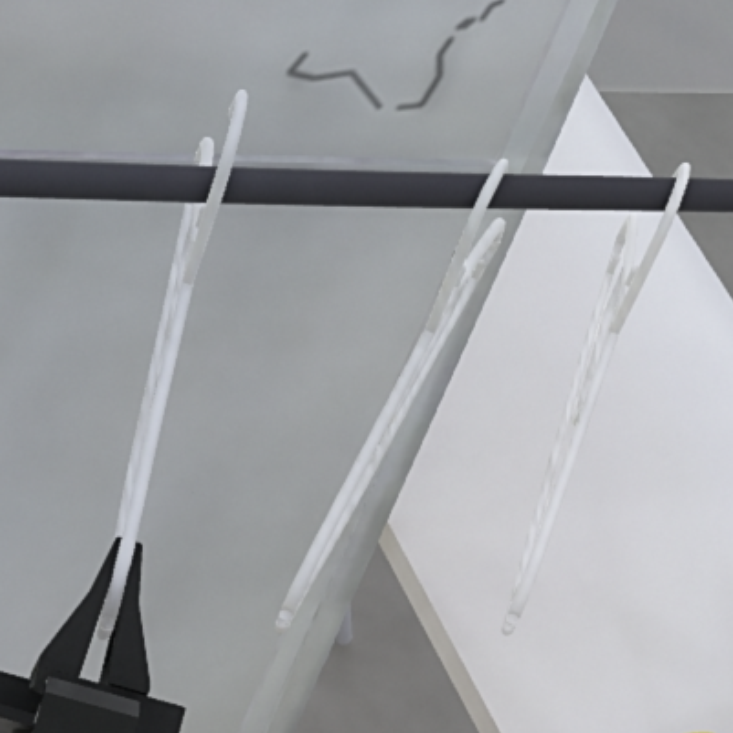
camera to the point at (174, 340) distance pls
Estimated at 1.29 meters.

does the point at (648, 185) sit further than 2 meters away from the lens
No.

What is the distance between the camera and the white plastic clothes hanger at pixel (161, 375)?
The white plastic clothes hanger at pixel (161, 375) sits about 1.28 meters away.

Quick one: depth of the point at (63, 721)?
It's about 1.12 meters away.

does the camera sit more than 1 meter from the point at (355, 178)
Yes.

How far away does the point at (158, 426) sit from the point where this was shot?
Close to 1.27 meters.

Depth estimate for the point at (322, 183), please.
The point at (322, 183) sits about 1.32 meters away.

